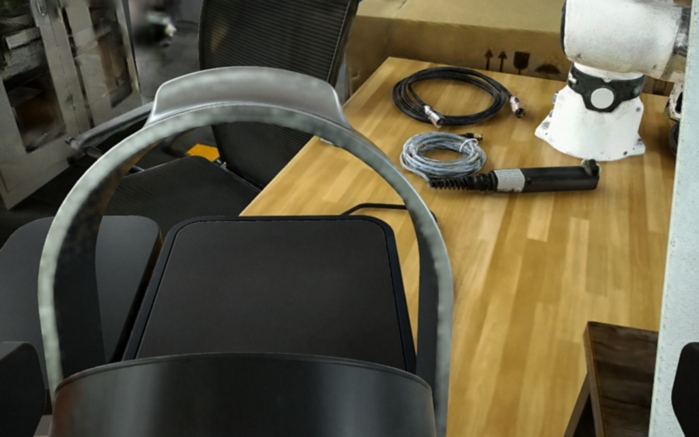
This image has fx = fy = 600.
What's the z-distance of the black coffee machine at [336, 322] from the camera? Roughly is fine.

approx. 26 cm

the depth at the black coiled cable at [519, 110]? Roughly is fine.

approx. 117 cm

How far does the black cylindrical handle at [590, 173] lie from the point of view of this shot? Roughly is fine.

approx. 93 cm

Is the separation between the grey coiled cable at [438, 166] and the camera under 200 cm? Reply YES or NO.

YES

